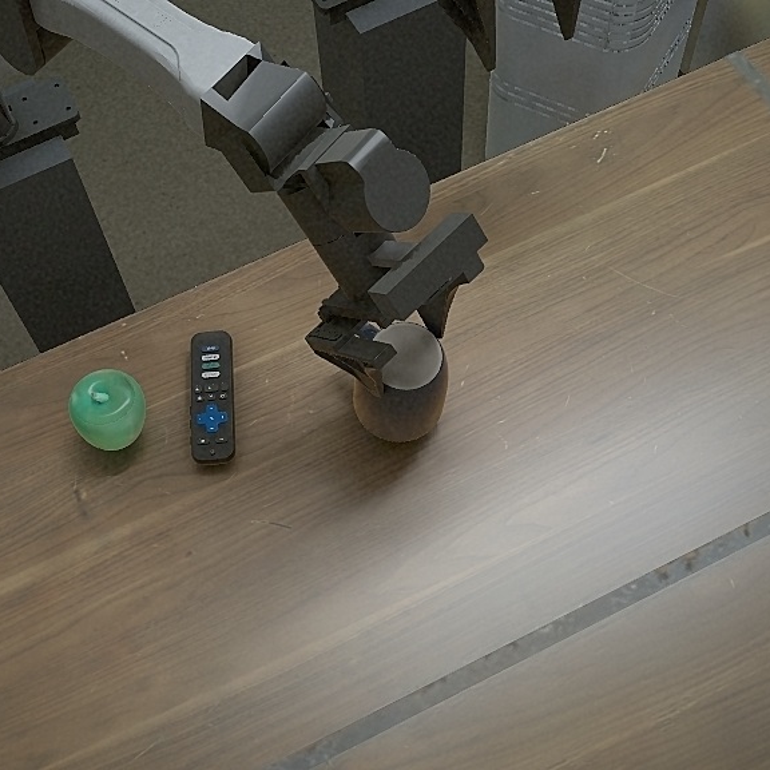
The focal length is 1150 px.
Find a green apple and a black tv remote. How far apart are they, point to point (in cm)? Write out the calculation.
Green apple: at (115, 399), depth ≈ 104.9 cm
Black tv remote: at (219, 373), depth ≈ 110.4 cm
Gap in the image plane ≈ 9.6 cm
Depth gap = 110.4 - 104.9 = 5.5 cm
Total distance = √(gap in the image plane² + depth gap²) = √(9.6² + 5.5²) = 11.1 cm
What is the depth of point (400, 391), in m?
0.97
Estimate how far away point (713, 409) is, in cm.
104.5
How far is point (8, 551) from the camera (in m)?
1.07
